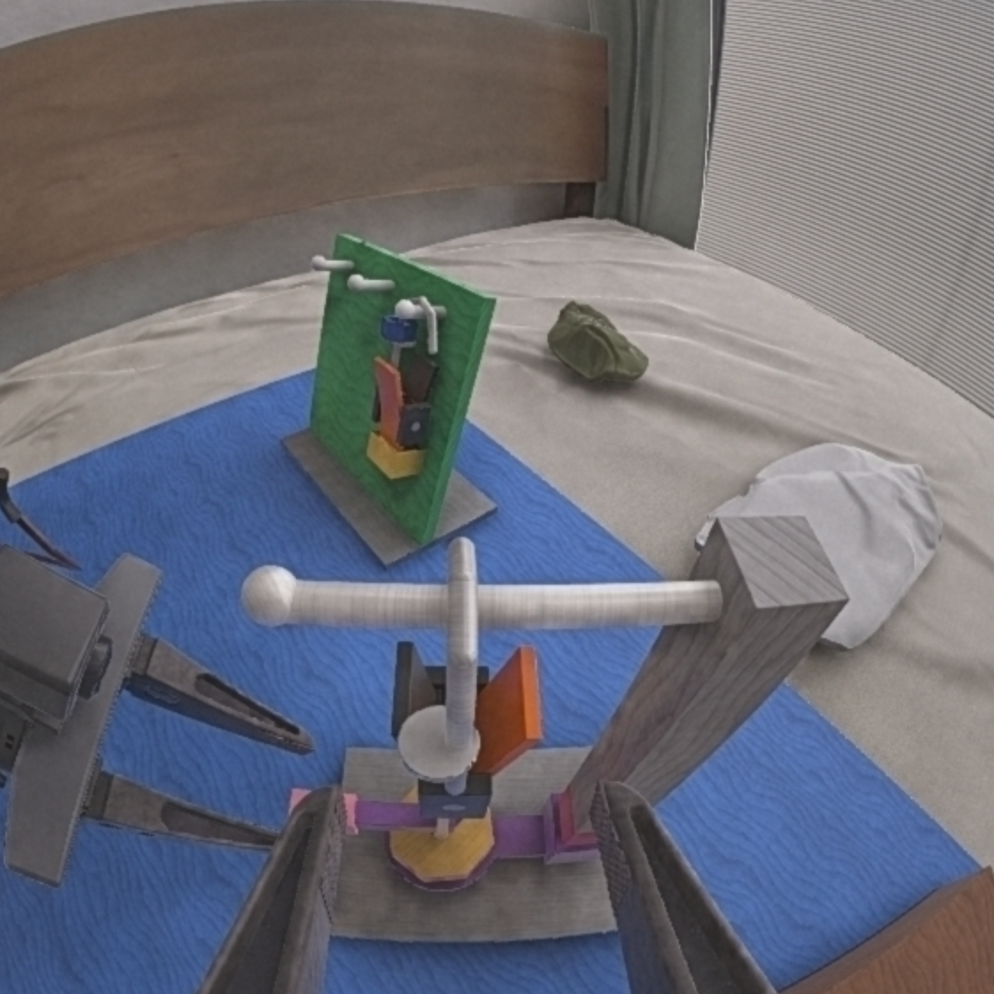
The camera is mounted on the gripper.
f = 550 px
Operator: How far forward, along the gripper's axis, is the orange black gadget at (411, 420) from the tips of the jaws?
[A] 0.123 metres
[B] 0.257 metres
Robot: B
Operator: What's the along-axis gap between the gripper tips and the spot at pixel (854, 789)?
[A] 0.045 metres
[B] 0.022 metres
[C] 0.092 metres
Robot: C
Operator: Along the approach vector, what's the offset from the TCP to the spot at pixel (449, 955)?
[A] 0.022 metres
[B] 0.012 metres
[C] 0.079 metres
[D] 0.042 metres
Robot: D
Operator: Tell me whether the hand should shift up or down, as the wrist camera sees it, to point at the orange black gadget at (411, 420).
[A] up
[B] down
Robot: A
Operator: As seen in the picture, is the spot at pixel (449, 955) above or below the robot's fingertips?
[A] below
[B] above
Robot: A
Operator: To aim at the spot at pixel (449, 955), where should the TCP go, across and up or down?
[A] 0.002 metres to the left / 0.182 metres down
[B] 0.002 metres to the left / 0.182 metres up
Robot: A
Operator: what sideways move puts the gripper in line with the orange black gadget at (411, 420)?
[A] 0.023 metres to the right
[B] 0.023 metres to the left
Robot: B
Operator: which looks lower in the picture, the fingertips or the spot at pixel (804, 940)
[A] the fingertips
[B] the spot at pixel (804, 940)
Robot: B
